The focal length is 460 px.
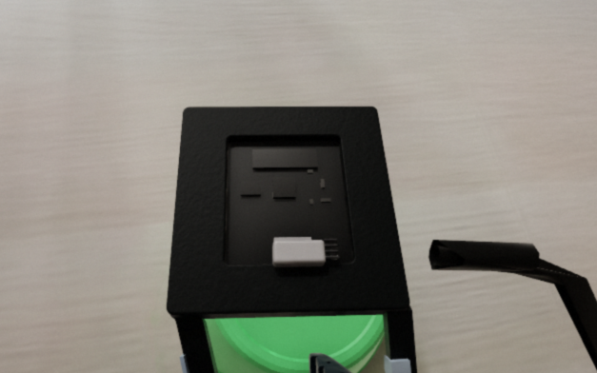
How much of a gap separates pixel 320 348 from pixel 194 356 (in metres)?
0.12

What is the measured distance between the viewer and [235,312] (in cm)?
8.8

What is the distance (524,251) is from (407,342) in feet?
0.10

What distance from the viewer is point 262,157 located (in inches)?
4.17

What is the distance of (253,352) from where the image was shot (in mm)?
199

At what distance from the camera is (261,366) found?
0.653 feet

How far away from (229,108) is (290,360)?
0.13 m

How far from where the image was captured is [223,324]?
200 mm

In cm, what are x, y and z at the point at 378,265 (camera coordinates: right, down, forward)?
(1.6, 1.6, 9.5)

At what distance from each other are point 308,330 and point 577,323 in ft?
0.38

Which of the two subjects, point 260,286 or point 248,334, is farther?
point 248,334

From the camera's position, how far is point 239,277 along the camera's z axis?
0.300 feet

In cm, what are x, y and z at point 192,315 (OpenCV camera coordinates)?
(-2.0, 2.5, 8.9)

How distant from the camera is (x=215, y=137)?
0.11 metres

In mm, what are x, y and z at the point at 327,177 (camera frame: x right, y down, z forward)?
(6, -2, 106)

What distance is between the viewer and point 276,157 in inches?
4.18

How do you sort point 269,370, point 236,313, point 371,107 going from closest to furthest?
point 236,313 → point 371,107 → point 269,370

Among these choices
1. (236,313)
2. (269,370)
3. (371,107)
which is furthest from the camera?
(269,370)

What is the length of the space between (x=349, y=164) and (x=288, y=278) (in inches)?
1.19

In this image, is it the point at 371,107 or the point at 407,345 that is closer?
the point at 407,345

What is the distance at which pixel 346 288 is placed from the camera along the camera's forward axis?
9.2cm

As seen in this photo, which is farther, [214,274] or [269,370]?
[269,370]
